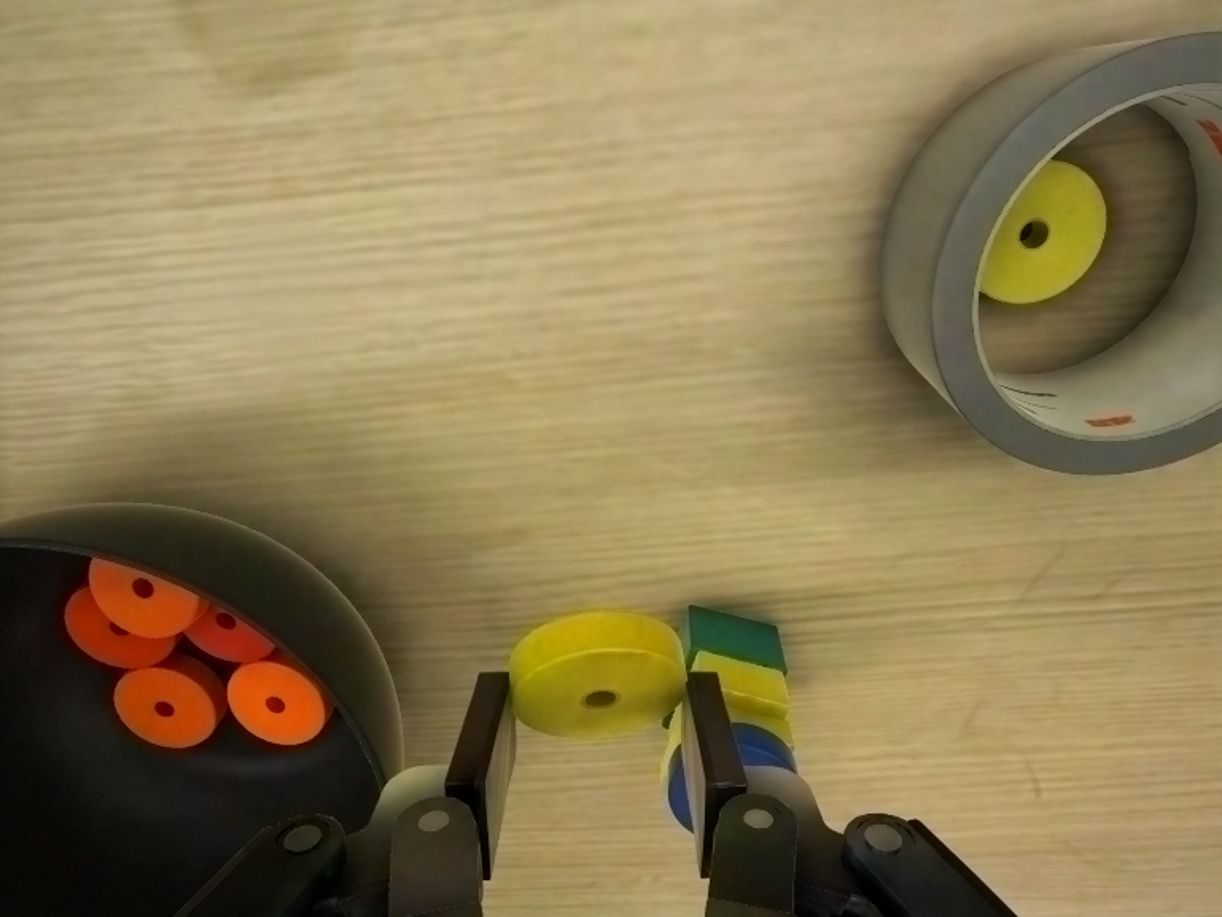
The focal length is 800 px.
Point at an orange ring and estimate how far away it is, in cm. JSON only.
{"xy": [190, 702], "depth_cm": 28.3}
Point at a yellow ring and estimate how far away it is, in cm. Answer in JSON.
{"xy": [624, 674], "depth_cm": 15.7}
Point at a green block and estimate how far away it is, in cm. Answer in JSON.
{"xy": [718, 642], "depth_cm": 25.4}
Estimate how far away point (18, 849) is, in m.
0.274
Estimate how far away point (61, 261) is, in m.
0.235
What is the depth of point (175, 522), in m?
0.221
